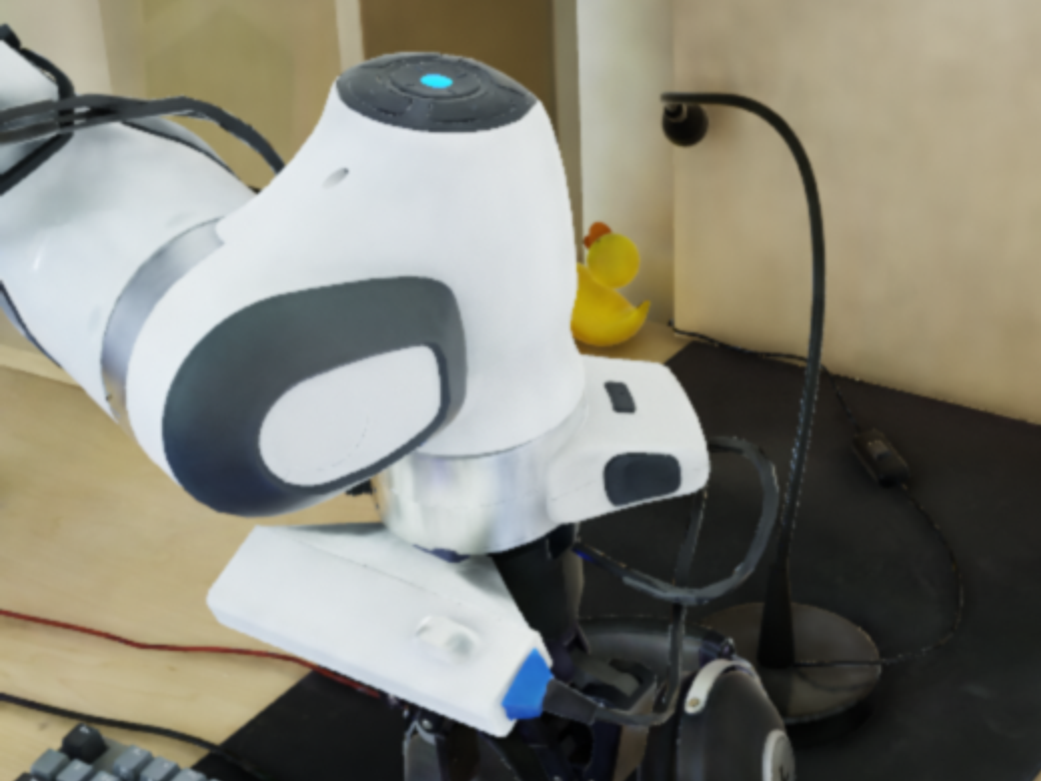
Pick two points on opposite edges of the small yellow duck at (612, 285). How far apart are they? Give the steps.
Real size ≈ 8.0 cm
Edges: (606, 345), (619, 234)
Size in the image = √((619 - 606)² + (345 - 234)²) = 112 px
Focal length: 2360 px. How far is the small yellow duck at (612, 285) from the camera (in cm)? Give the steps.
Depth = focal length × real size / size in the image = 2360 × 8.0 / 112 = 168.6 cm
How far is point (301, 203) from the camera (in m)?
0.80
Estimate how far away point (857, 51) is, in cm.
150.9
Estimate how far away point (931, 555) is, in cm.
143.5
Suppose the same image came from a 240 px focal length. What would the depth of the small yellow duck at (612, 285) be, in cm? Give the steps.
Depth = focal length × real size / size in the image = 240 × 8.0 / 112 = 17.1 cm
